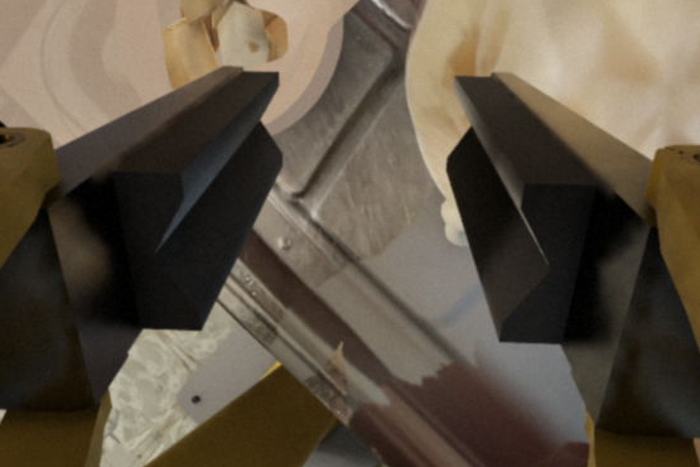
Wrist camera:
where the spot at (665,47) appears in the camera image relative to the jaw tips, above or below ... above
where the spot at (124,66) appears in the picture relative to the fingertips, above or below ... above
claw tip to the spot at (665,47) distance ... 5.2 in
